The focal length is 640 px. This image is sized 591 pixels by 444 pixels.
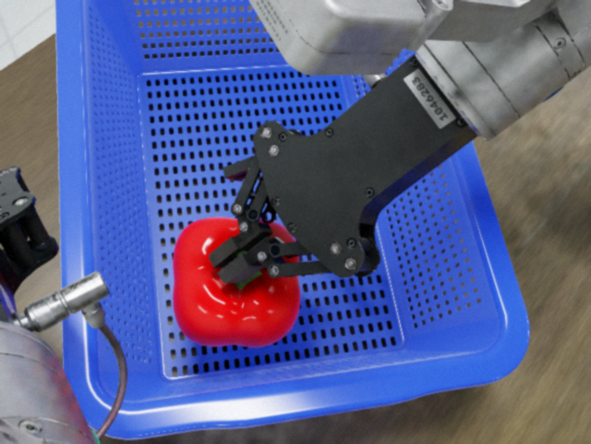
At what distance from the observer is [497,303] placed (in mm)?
388

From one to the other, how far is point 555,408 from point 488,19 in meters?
0.35

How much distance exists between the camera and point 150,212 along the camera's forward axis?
1.617ft

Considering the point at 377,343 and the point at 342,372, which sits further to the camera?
the point at 377,343

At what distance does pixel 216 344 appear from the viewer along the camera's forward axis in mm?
361

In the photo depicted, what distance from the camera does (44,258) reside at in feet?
0.82

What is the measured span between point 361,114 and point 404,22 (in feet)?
0.39

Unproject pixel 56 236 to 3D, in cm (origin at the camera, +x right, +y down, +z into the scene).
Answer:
(-18.2, 1.1, 48.5)

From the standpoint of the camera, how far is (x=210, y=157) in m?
0.52

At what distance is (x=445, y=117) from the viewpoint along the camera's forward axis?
28.3cm

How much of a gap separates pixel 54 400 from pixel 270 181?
184 mm

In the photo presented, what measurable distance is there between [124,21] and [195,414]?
320 mm

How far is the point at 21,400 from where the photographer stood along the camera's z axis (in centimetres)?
14.6

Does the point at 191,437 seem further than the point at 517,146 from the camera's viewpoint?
No

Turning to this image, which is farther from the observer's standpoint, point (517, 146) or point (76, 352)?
point (517, 146)

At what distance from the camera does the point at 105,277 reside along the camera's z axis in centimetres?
38.2

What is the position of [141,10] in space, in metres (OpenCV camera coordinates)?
(-0.121, -0.166, 0.501)
